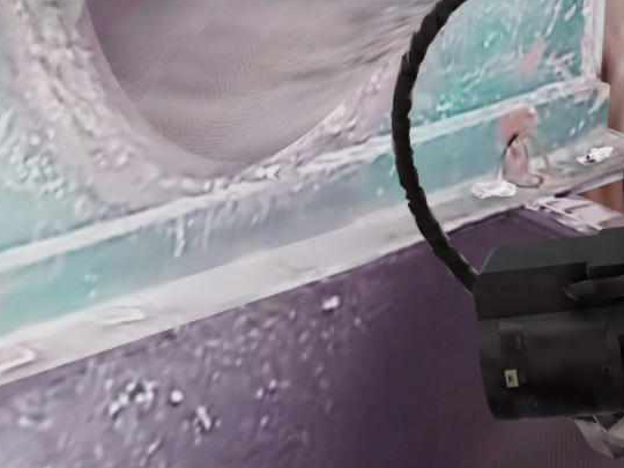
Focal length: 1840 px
How much distance separates the camera from the spot at pixel <173, 374>?
A. 69.2 inches
B. 46.8 inches
B
distance camera the spot at pixel <136, 170>
A. 39.7 inches
B. 18.1 inches
A
If I'm looking through this camera, how far away is the spot at pixel <402, 42>?
A. 22.7 inches
B. 13.8 inches
C. 8.4 inches
D. 37.3 inches
D
